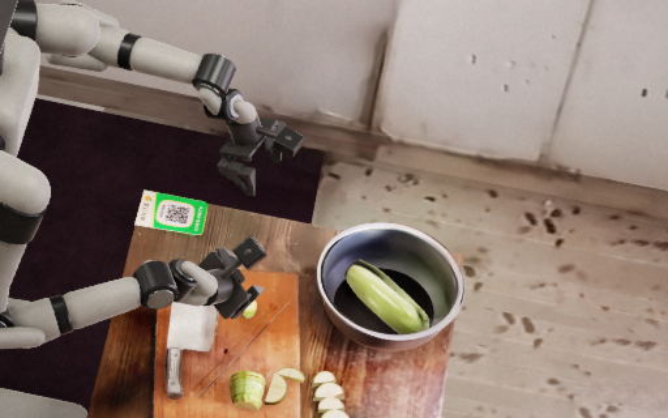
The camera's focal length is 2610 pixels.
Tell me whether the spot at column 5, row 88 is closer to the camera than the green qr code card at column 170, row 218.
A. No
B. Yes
B
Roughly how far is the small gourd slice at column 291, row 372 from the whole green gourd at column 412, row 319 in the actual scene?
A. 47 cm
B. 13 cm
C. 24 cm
C
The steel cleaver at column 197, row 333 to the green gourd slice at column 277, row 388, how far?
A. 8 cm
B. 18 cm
B
